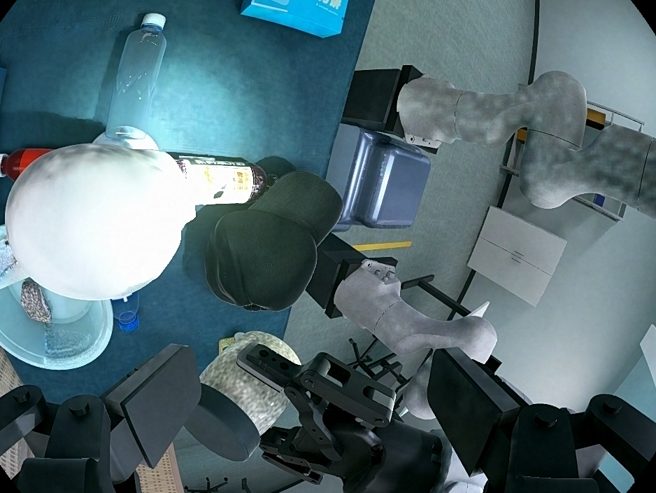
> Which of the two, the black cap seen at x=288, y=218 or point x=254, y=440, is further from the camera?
the black cap seen at x=288, y=218
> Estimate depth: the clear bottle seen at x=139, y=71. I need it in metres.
0.222 metres
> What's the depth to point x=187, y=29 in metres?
0.263 metres
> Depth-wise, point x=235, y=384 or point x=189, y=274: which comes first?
point x=235, y=384
